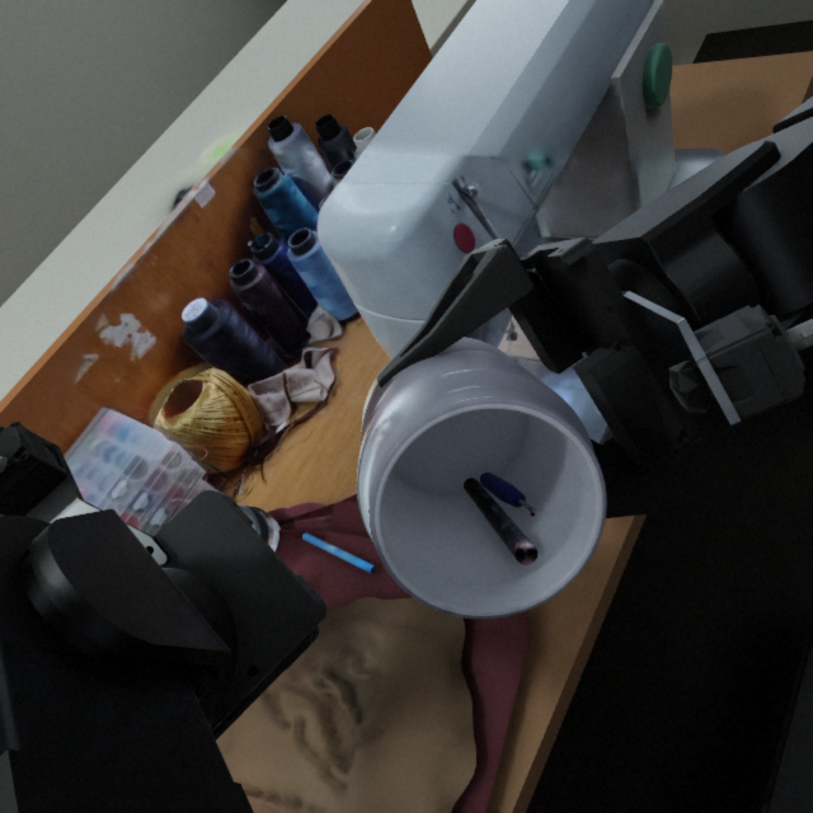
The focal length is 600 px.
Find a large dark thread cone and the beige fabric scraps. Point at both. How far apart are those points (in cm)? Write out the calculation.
Large dark thread cone: at (230, 348), depth ≈ 67.1 cm
Beige fabric scraps: at (271, 403), depth ≈ 69.3 cm
Difference across the image ≈ 7.3 cm
Depth difference = 69.3 − 67.1 = 2.2 cm
Distance = √(difference across the image² + depth difference²) = √(7.3² + 2.2²) = 7.6 cm
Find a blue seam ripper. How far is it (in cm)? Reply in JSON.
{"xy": [511, 498], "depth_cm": 27.7}
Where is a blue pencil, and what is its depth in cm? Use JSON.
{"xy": [357, 560], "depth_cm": 52.1}
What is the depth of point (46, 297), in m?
1.04
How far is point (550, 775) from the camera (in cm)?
103.1
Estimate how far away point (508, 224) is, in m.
0.36
